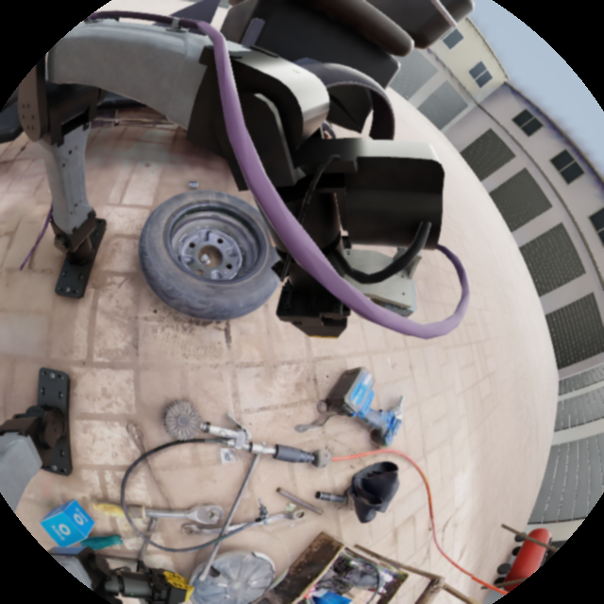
Distance, the grey metal bar at (x=235, y=504) to the ratchet at (x=208, y=511) (inches)? Roughly 2.3 in.
I'd like the distance from the camera to the surface at (x=51, y=417). Report lengths in inches. Roughly 8.0 in.
Between the open wooden toolbox at (x=309, y=568) and the grey hubcap at (x=249, y=576), what's the distance (inches)? Roughly 5.3 in.
Find the distance between the ratchet at (x=208, y=511) and the camera. Report lengths in inches. Roughly 12.7 in.
